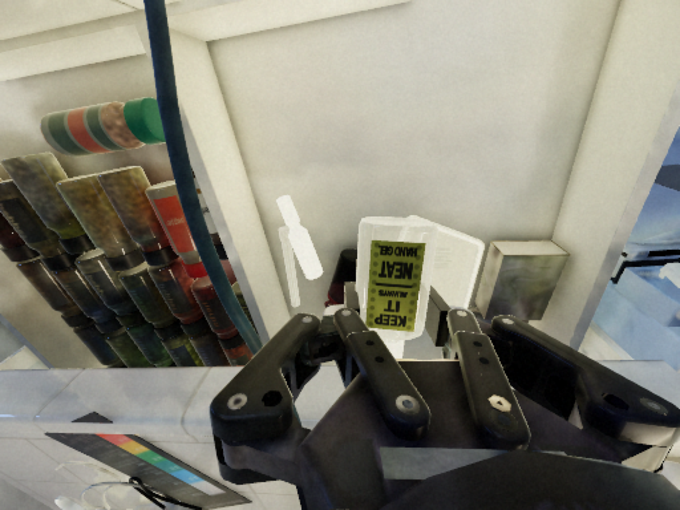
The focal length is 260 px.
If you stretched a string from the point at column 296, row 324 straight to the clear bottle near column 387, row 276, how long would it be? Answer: 2.2 inches.
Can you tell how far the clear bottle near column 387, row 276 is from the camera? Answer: 5.6 inches.
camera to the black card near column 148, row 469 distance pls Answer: 11.4 inches.
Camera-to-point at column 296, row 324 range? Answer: 4.6 inches.
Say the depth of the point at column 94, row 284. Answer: 13.5 inches.
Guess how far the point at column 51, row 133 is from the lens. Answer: 9.8 inches.
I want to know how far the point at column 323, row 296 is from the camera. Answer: 14.9 inches.
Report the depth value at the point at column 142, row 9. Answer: 6.9 inches.
